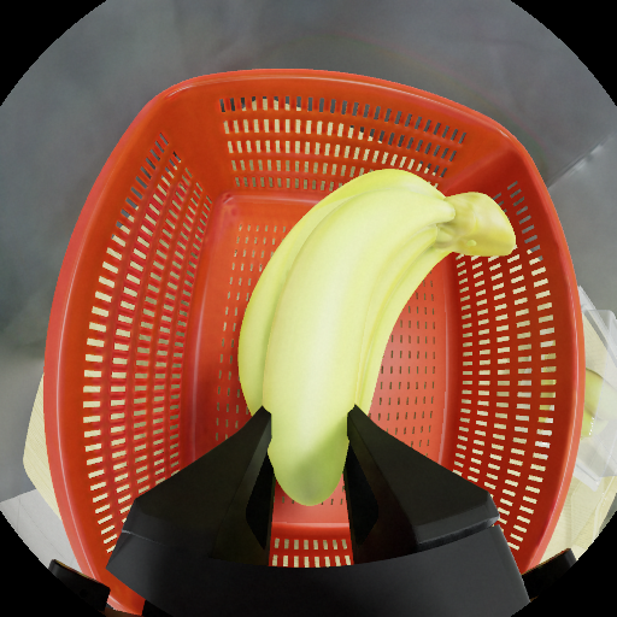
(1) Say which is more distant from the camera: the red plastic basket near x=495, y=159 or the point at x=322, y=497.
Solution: the red plastic basket near x=495, y=159
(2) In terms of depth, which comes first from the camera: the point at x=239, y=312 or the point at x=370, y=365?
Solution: the point at x=370, y=365
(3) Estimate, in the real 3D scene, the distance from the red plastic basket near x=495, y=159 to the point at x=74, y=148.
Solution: 0.314 m
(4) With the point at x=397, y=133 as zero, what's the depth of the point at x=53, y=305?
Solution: -0.066 m
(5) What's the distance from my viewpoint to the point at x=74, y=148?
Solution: 0.103 m
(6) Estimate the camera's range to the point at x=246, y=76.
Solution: 0.105 m
